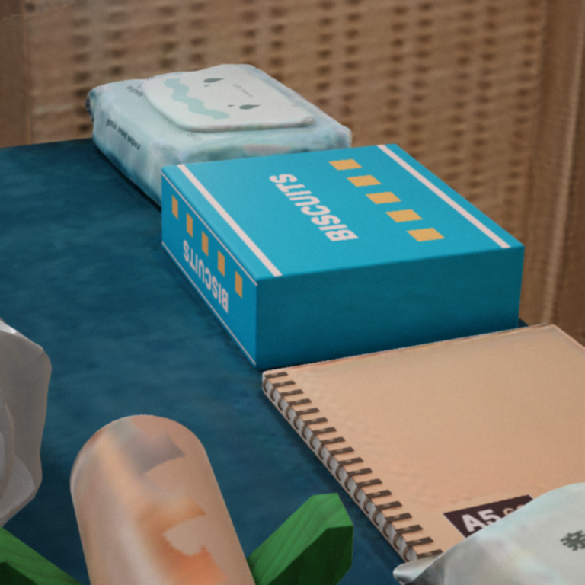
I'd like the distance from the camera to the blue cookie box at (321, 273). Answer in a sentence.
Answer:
The depth is 77.5 cm.
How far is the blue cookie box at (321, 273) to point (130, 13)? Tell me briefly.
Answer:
Just about 40.0 cm.
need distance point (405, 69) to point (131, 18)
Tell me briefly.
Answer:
Roughly 23.8 cm in a straight line.
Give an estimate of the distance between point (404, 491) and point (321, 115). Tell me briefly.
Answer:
About 38.0 cm apart.
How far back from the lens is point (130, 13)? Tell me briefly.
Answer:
Around 111.2 cm.
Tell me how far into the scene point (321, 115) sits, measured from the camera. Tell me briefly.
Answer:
Maybe 99.6 cm.
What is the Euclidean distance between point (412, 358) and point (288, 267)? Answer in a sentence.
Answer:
I get 7.1 cm.
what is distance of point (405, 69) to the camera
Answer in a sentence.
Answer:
Its depth is about 125.3 cm.
